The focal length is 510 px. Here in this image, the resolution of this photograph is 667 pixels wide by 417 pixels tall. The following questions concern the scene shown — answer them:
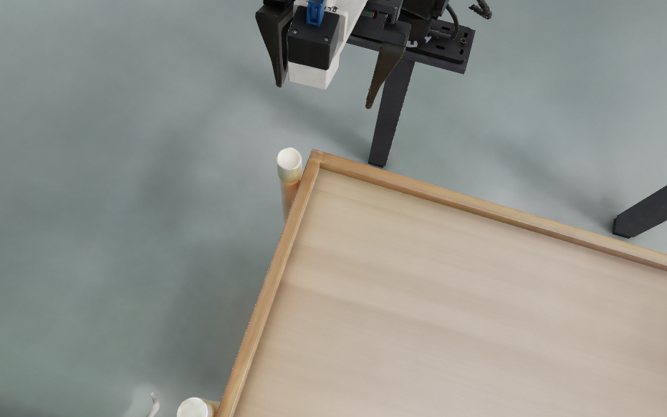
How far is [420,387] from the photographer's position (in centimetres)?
44.8

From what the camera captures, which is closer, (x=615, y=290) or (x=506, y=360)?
(x=506, y=360)

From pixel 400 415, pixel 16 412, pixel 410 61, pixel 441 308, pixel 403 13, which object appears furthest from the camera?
pixel 16 412

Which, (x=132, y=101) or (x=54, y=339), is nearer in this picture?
(x=54, y=339)

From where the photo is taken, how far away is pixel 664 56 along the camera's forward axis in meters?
1.427

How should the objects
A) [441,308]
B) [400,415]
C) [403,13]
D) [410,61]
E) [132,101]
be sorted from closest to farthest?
[400,415] < [441,308] < [403,13] < [410,61] < [132,101]

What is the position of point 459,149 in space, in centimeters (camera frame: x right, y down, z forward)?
(32.4, -15.2, 130.2)

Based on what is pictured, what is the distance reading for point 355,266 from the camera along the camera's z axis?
1.593ft

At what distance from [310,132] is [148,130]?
0.412 meters

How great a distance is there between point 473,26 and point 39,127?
1.197m

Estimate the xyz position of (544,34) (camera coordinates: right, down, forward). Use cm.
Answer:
(59.9, -49.6, 144.2)

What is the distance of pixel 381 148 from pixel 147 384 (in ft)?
2.398

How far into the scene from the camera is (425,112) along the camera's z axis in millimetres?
1337

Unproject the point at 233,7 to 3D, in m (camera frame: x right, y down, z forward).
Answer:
(-0.284, -0.569, 1.442)

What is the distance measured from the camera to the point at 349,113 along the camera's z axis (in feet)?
4.362

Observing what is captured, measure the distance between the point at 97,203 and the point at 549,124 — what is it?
116.3 cm

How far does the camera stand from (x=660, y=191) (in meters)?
1.072

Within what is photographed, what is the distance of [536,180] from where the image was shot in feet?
4.187

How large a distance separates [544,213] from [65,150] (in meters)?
1.197

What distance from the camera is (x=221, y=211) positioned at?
122.2 centimetres

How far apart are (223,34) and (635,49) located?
1158mm

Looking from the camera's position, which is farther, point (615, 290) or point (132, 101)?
point (132, 101)

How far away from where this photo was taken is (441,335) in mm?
466
